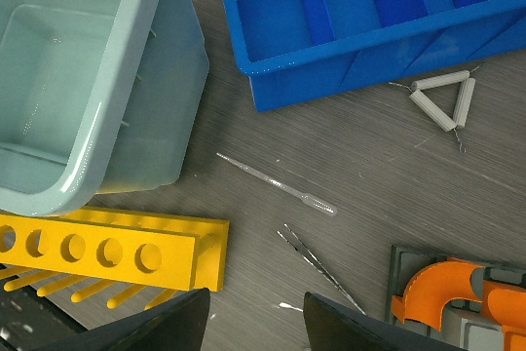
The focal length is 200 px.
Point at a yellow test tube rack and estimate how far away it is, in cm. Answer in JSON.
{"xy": [118, 257], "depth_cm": 23.1}
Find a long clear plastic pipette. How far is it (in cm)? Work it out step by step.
Pixel: (323, 208)
Edge pixels: (217, 153), (336, 213)
Apparent size = √((336 - 217)² + (213 - 153)²) = 133 px
Real size ≈ 15.3 cm
Distance from the camera = focal length × real size / apparent size = 200 × 15.3 / 133 = 23.0 cm
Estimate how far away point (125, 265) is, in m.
0.150
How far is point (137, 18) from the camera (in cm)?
10.9
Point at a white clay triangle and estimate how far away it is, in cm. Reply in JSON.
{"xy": [463, 100], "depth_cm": 21.4}
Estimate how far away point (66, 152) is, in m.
0.263
